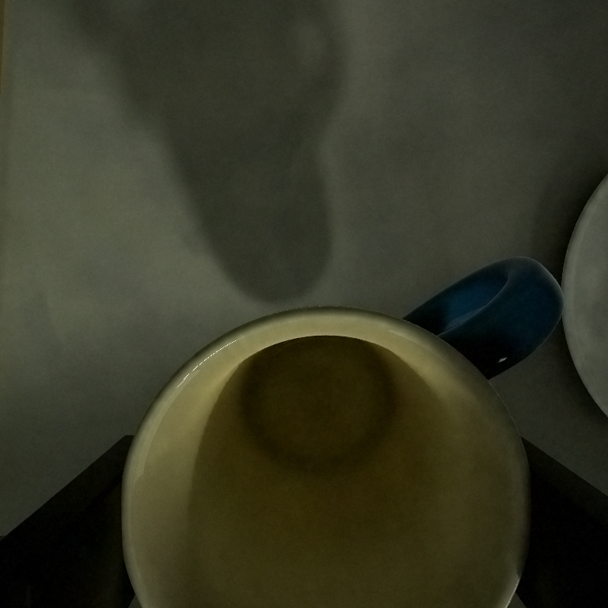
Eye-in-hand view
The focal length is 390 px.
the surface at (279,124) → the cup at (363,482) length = 14.0 cm
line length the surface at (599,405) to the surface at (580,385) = 1.6 cm
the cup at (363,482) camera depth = 10.7 cm
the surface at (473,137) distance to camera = 16.4 cm
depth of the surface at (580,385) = 16.7 cm
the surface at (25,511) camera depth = 16.9 cm
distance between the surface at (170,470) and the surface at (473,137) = 16.8 cm
